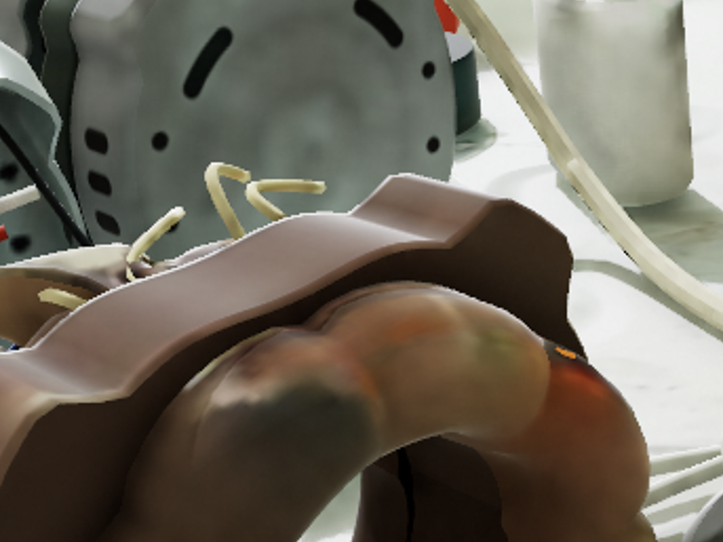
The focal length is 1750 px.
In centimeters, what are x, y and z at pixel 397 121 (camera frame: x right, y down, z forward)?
(0.8, -3.3, 38.9)

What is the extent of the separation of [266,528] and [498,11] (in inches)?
21.64

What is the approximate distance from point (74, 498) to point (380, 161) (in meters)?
0.225

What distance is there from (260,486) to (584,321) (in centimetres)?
21.5

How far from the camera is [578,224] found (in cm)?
43.4

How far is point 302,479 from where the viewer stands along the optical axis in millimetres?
166

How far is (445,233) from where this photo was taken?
7.69 inches

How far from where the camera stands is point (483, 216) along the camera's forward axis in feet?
0.640

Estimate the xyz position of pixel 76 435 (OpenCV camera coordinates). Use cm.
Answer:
(-2.7, 1.6, 17.0)

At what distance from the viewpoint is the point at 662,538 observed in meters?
0.278

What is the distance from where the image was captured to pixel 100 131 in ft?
1.166

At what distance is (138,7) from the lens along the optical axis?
0.345m

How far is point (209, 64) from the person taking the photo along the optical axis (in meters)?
0.357

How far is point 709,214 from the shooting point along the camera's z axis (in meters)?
0.429

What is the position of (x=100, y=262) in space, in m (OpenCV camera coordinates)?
(-0.030, -0.001, 0.204)
